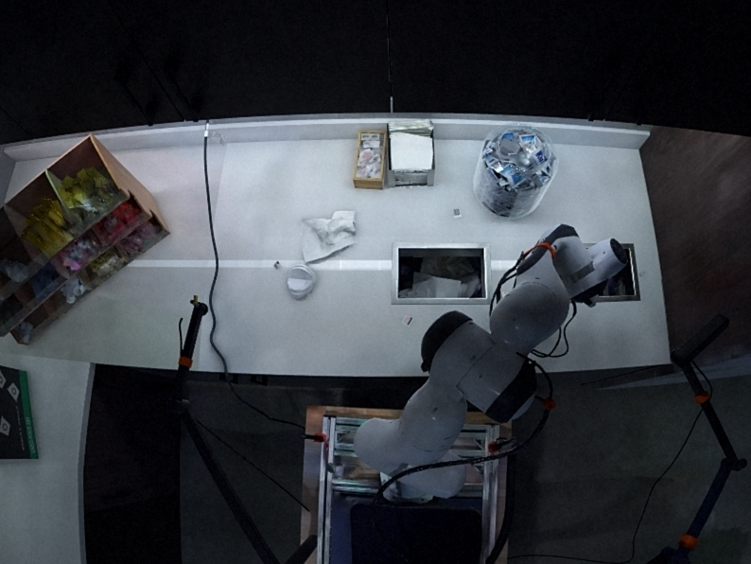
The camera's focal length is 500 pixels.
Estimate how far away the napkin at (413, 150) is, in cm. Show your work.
Real span ~ 12.2 cm
Edge pixels: (391, 150), (433, 150)
Apparent span = 433 - 391 = 42 px
Depth = focal length * real span / apparent span = 500 * 12.2 / 42 = 145.2 cm
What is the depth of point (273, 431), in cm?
208.2
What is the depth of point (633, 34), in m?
0.68
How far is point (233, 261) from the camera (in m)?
1.43
